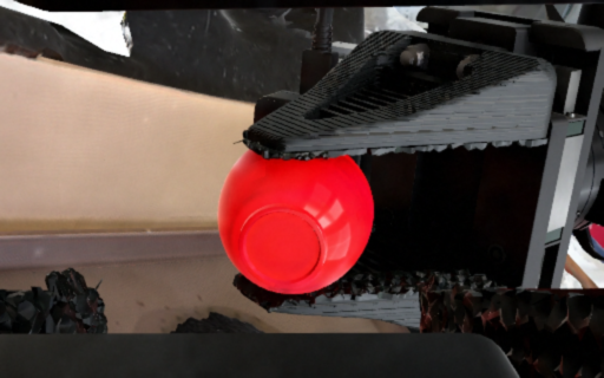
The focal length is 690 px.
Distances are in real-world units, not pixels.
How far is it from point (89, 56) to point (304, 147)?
272mm

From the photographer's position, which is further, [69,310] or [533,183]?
[533,183]

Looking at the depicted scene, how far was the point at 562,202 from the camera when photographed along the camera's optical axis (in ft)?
0.680

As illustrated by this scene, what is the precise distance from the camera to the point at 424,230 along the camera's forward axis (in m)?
0.239

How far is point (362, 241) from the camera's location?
175 mm

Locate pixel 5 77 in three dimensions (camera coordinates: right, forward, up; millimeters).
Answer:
(-151, 354, 57)

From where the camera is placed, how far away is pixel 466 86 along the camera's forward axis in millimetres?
180

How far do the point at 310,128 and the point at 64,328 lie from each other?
85mm

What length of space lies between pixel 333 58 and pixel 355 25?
0.367 metres

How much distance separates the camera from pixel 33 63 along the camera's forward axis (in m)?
0.360

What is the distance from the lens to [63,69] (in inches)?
14.64

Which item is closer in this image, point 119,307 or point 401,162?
point 401,162

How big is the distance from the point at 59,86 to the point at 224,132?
12.9cm

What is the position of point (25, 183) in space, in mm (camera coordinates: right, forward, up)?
(-156, 391, 3)

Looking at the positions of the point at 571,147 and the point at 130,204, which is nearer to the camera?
the point at 571,147

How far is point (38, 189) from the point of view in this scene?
399 millimetres

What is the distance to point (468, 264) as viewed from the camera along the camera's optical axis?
0.715 feet
